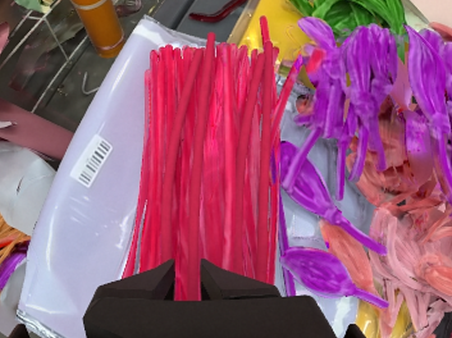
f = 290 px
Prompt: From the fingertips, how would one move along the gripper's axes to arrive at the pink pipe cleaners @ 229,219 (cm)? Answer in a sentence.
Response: Go 2.6 cm to the right, 2.2 cm up and 2.0 cm forward.

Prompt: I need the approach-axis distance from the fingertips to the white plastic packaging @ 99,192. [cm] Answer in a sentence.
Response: The white plastic packaging @ 99,192 is 5.9 cm ahead.

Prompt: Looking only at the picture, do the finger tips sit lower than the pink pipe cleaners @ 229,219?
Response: Yes.

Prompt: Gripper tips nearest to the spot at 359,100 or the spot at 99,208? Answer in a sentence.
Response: The spot at 99,208 — that one's closer.

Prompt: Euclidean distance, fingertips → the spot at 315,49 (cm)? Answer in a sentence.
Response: Distance is 19.1 cm.

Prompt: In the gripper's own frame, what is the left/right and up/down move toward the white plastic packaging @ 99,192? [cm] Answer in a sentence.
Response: To line the gripper up with the white plastic packaging @ 99,192 in its own frame, it should move 6.6 cm to the left and 2.8 cm up.

